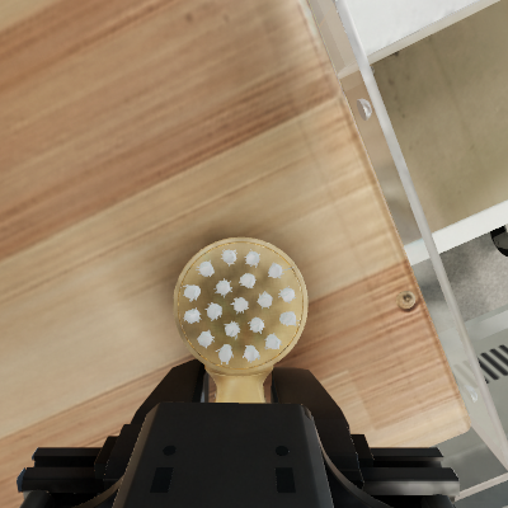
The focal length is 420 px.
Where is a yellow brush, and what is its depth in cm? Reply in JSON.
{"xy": [215, 307], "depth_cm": 10.8}
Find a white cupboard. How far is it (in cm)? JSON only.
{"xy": [451, 240], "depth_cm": 22.4}
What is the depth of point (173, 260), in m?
0.144
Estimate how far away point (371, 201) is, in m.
0.140
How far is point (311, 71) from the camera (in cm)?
12.9
